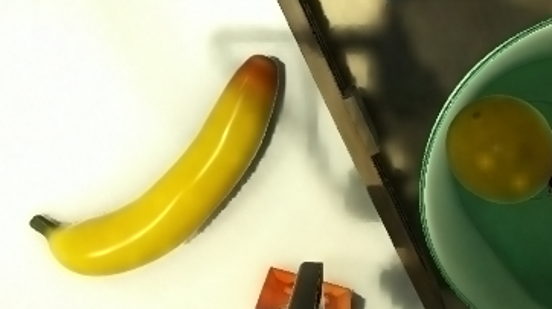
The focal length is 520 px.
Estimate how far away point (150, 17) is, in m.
0.294
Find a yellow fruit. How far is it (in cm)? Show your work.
Pixel: (499, 143)
Edge pixels: (500, 94), (500, 203)
Size in the image = 203 − 94 = 109 px
Actual size ≈ 5.5 cm
Distance = focal length × actual size / size in the image = 520 × 5.5 / 109 = 26.2 cm
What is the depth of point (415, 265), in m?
0.268
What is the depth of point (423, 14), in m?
0.287
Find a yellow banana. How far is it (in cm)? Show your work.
Pixel: (240, 133)
Edge pixels: (61, 264), (272, 108)
Size in the image = √((272 − 61)² + (264 − 108)²) = 262 px
Actual size ≈ 14.9 cm
Distance = focal length × actual size / size in the image = 520 × 14.9 / 262 = 29.6 cm
